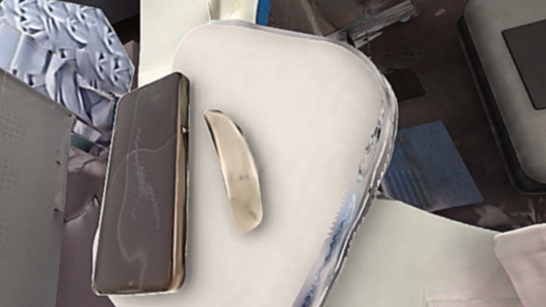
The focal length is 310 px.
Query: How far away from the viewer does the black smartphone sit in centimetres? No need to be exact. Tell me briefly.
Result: Estimated at 25 centimeters.
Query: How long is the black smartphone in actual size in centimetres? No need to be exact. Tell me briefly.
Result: Probably 16 centimeters.
